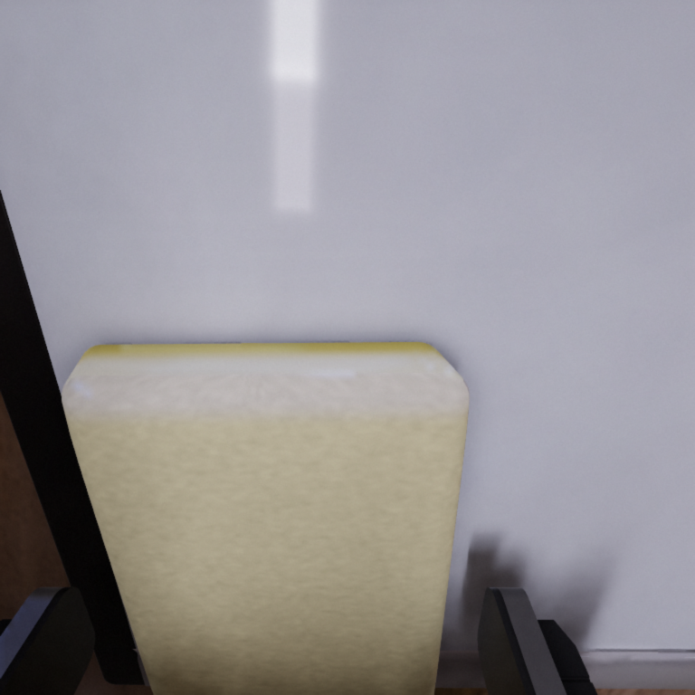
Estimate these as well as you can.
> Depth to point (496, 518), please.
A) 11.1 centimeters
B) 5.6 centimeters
A
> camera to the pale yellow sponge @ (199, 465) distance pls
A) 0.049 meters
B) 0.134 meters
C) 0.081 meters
C
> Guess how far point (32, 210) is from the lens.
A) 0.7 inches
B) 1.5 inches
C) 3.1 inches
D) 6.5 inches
C
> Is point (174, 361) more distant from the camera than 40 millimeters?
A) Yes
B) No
A
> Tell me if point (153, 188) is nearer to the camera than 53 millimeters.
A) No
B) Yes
A
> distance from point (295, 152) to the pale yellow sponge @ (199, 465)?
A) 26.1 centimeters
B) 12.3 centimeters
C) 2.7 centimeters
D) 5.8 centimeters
D
